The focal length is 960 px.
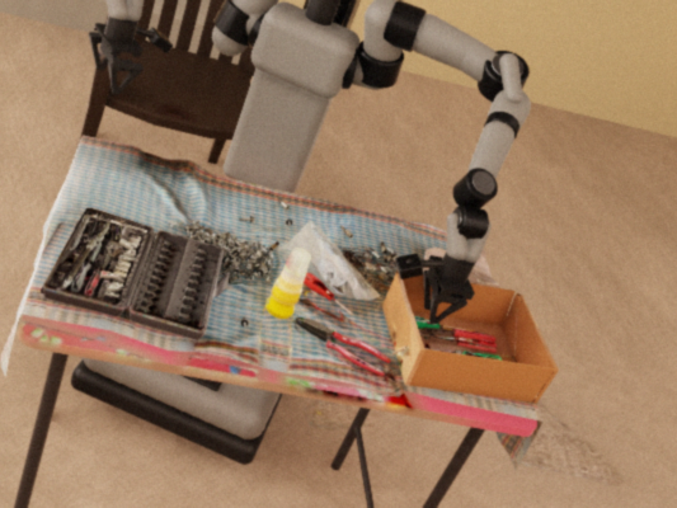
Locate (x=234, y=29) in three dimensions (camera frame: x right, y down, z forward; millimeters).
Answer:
(-214, -462, 1979)

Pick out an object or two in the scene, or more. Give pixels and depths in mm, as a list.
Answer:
- red handled pliers [323, 334]: 1705 mm
- dark grey tool case [186, 296]: 1626 mm

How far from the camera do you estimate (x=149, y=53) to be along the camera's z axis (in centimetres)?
306.9

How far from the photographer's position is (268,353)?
64.06 inches

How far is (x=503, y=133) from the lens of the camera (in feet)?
5.819

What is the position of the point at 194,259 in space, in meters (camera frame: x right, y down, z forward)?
(-0.257, 0.010, 1.723)

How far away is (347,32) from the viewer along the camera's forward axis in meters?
1.968

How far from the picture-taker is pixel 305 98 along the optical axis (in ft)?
6.614

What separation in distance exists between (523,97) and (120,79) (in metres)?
1.464

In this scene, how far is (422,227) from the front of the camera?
2154 millimetres

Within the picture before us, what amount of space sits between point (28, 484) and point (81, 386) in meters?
0.603

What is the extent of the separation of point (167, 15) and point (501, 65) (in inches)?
63.30

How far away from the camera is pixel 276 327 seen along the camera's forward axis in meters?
1.694

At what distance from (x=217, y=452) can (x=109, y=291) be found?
2.866 feet

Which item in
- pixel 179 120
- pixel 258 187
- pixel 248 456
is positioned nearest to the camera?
pixel 258 187

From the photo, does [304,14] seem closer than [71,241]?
No

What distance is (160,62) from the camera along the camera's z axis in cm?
304.7
